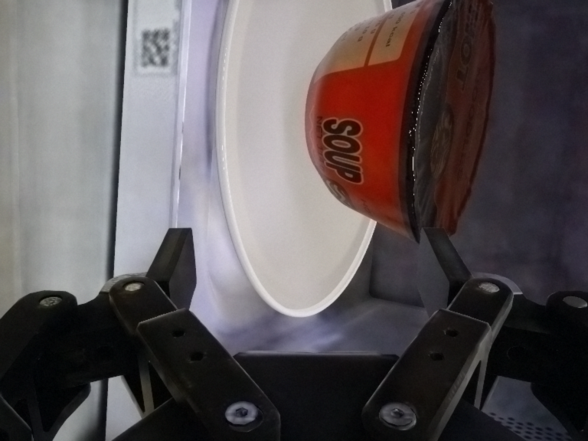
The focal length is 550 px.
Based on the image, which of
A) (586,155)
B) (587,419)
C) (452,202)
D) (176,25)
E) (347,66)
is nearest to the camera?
(587,419)

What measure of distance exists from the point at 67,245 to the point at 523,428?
0.679 ft

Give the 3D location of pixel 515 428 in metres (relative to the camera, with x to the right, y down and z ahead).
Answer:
(0.093, 0.087, 0.231)

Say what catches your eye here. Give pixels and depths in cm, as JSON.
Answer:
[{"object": "instant noodle container", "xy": [377, 87], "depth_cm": 25.8}]

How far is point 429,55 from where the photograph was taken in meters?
0.242

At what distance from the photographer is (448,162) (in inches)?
12.08

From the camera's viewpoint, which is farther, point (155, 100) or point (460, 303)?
point (155, 100)

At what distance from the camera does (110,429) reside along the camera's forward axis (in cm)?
24.6

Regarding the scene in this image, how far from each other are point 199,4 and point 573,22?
304 millimetres

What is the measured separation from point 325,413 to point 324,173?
0.692ft

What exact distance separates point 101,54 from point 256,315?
15.3 cm

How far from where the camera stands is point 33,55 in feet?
0.668

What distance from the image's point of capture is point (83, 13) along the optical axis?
22.4cm

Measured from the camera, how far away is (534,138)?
0.415m

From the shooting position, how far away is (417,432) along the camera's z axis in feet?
0.282

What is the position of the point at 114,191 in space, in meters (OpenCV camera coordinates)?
(-0.083, -0.013, 0.254)

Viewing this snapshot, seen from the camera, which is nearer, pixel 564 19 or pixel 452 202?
pixel 452 202

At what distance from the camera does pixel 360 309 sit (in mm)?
408
